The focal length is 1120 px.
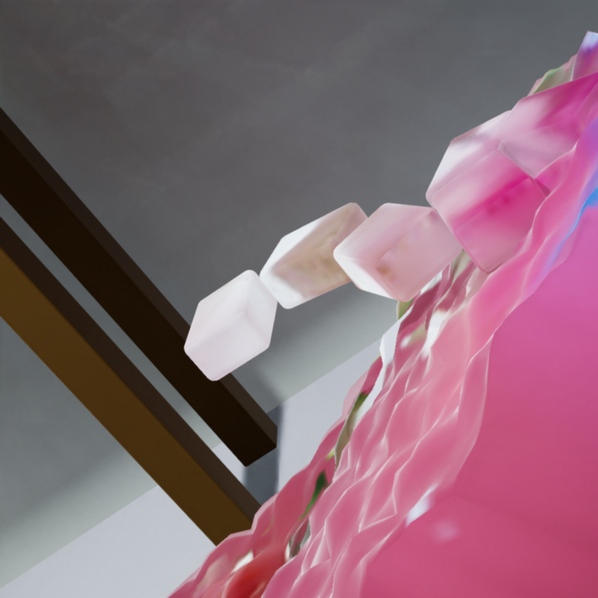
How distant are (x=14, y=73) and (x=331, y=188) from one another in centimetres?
31.6

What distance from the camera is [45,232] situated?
3.306ft

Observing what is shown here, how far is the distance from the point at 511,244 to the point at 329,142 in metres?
0.655

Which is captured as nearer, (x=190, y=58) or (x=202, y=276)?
(x=190, y=58)

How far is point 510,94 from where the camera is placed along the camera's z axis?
1.041 metres

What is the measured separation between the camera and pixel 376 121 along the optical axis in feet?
3.453

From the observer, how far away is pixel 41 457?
120.3cm

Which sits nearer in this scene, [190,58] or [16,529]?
[190,58]

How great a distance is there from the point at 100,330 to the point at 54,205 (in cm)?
15.3

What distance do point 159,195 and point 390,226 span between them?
2.124 ft

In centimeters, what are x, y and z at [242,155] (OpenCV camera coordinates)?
(-5.4, -13.7, 106.7)

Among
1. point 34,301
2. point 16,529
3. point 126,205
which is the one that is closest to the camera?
point 34,301

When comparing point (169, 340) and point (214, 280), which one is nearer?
point (169, 340)

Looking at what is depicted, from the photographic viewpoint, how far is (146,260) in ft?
3.643

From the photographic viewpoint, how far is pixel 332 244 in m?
0.502

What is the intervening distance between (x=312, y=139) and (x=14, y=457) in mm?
476

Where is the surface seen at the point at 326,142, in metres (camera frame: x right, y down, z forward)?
(0.026, -0.149, 1.061)

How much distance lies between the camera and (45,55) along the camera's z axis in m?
1.030

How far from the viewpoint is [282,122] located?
1053mm

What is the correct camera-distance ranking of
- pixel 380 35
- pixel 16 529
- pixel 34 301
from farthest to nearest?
pixel 16 529
pixel 380 35
pixel 34 301

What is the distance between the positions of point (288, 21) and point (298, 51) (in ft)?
0.093

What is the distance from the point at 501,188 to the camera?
16.44 inches

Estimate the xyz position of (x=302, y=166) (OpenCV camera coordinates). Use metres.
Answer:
(0.003, -0.127, 1.071)
